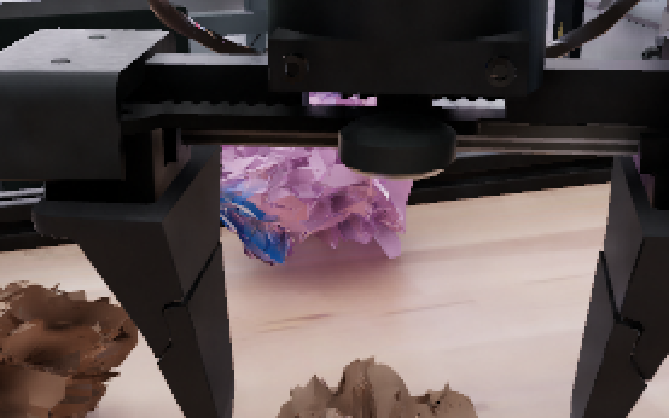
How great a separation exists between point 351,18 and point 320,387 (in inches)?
3.99

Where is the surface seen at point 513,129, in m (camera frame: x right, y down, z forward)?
(0.036, -0.016, 0.257)

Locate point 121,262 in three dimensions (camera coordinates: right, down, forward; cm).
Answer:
(-4.4, 1.1, 25.3)

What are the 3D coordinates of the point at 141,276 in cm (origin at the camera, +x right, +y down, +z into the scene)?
(-4.0, 1.4, 25.5)

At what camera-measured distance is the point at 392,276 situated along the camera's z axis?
1.542 feet

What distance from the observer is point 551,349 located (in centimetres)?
40.8

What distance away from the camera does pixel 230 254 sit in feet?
1.620

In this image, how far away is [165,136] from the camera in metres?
0.262

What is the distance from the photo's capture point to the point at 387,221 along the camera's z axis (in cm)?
46.4

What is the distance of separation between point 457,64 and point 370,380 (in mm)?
98

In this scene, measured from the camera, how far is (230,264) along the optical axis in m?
0.484

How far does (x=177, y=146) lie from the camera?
26.2cm

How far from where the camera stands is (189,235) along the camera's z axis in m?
0.266

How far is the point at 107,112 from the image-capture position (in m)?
0.244
